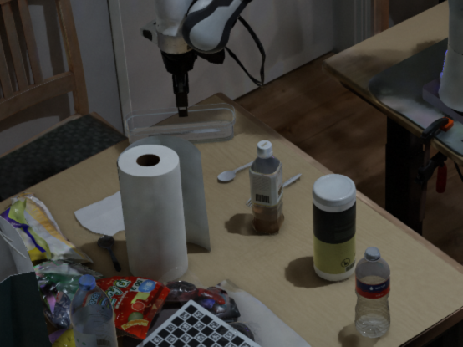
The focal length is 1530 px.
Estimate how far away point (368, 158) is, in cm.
459.2
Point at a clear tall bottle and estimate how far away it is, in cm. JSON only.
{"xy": [97, 331], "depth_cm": 279.3}
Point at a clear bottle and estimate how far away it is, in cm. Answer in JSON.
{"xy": [262, 207], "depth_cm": 317.3}
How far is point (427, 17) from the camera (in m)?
3.715
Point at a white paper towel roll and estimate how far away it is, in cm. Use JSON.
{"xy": [154, 197], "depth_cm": 299.1}
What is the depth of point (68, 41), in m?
4.036
